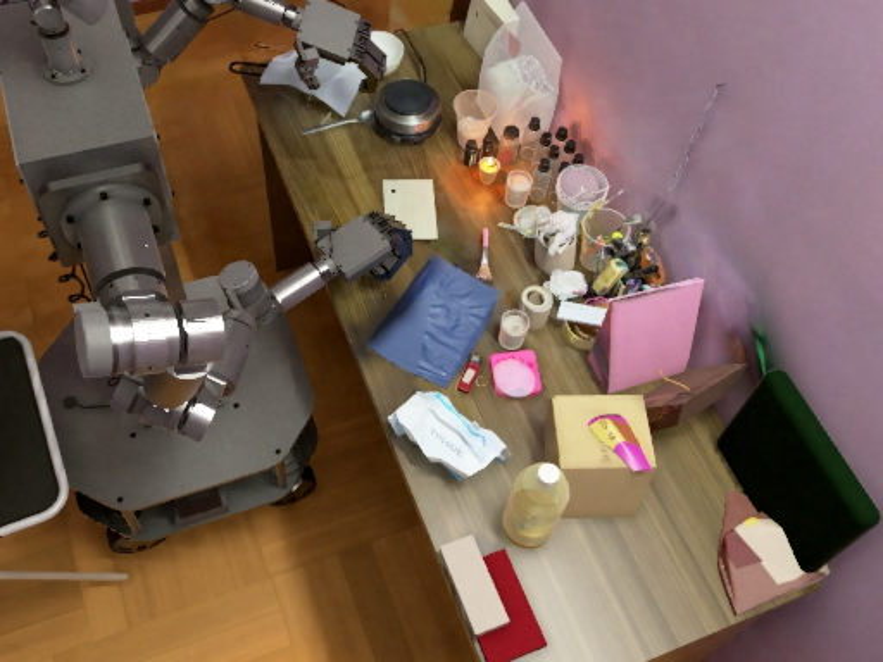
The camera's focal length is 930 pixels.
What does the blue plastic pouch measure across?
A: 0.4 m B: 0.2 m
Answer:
B
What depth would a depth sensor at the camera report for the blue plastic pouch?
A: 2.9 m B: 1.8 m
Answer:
B
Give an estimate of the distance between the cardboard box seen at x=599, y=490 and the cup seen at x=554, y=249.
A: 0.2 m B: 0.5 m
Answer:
B
